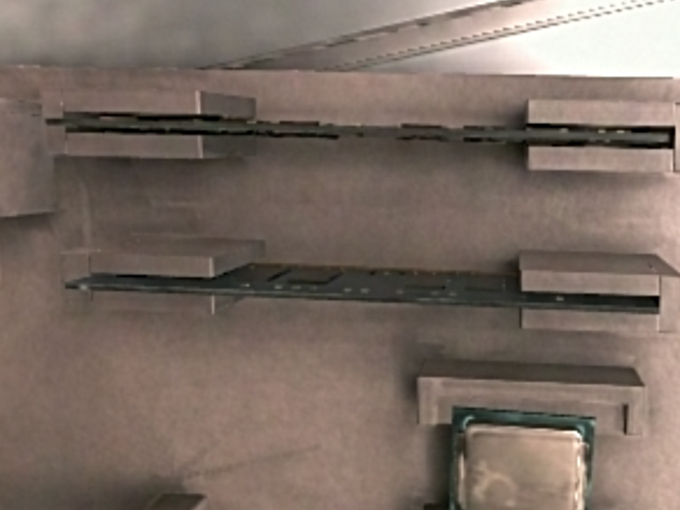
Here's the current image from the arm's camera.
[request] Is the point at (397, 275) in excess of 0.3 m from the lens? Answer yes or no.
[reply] no
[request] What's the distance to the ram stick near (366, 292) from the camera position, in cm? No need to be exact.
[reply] 12
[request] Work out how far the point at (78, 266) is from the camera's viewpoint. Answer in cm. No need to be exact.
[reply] 15
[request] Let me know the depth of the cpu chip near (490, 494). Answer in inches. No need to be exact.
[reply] 5
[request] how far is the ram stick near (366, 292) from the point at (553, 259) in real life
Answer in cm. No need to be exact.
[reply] 5
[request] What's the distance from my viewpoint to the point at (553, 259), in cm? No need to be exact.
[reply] 12
